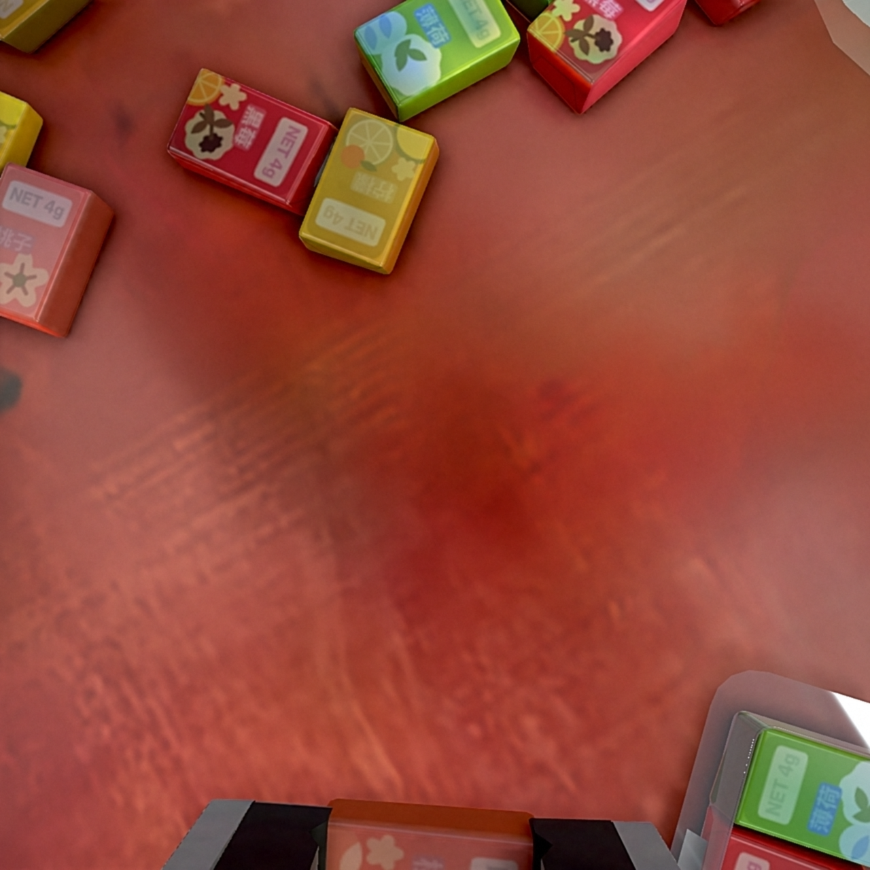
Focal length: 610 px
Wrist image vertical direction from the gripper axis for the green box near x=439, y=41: up
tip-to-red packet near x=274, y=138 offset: left by 0.028 metres, then up by 0.107 metres, then forward by 0.024 metres
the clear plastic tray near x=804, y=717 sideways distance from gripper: right by 0.058 metres
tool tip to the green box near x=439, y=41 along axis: 0.023 metres
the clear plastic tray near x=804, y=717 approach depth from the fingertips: 0.019 metres
